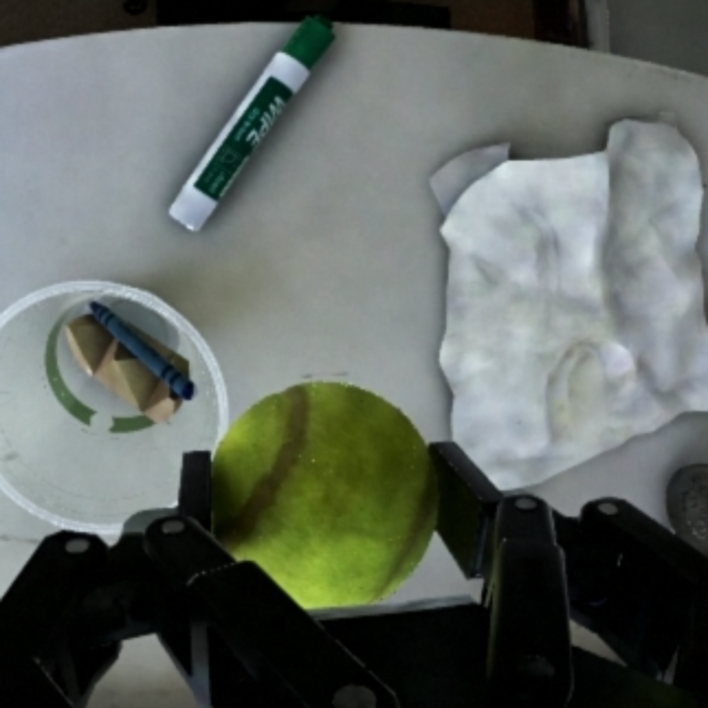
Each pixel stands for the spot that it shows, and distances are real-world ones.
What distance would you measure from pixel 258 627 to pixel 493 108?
29.9cm

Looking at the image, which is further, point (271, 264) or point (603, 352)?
point (603, 352)

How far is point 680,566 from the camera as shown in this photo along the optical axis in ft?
0.344

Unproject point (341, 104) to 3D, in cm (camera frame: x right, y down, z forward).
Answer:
(-0.3, -12.3, 29.3)

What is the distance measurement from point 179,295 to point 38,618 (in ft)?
0.767

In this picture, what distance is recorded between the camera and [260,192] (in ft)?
0.971

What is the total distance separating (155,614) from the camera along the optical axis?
0.108 metres

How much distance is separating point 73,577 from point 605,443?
1.175 ft

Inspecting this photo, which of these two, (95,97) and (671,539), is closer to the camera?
(671,539)

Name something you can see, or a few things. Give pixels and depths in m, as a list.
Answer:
- green marker (258, 113): 0.268 m
- brown wooden block (95, 344): 0.279 m
- white crumpled paper (550, 368): 0.351 m

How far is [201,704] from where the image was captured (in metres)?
0.098

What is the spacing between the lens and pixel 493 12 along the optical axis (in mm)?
1331

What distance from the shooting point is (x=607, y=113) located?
1.070 feet

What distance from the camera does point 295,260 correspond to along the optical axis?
30.9 cm

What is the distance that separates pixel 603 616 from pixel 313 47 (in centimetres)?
25.5

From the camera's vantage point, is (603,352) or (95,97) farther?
(603,352)

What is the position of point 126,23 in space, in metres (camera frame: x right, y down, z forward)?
(-0.460, -0.726, 1.153)

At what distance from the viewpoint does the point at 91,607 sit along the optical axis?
10.0 centimetres
